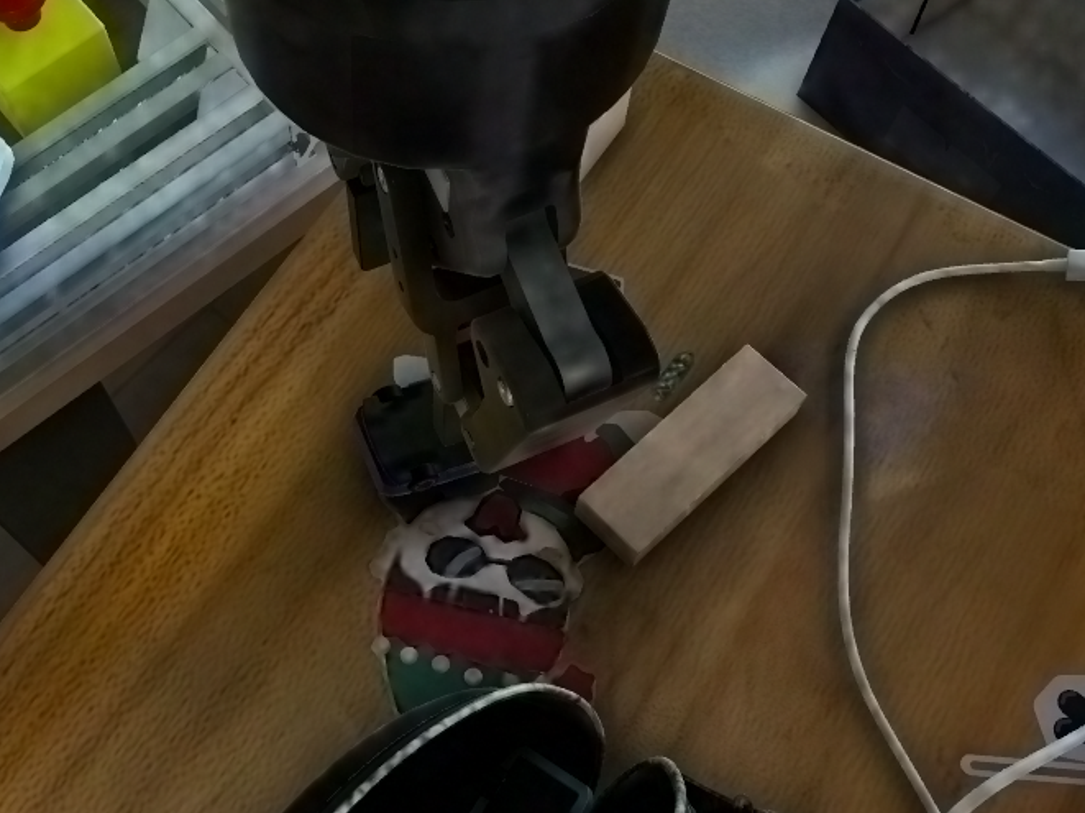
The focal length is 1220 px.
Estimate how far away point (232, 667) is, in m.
0.366
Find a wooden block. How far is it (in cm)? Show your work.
Location: (675, 480)
Opposite edges: (599, 537), (777, 370)
Size in the image = sqrt((777 - 599)**2 + (537 - 370)**2) = 244 px
Actual size ~ 7.7 cm
Distance from the camera = focal length * actual size / size in the image = 1220 * 7.7 / 244 = 38.5 cm
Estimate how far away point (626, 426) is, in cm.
38.8
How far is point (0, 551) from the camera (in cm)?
137.5
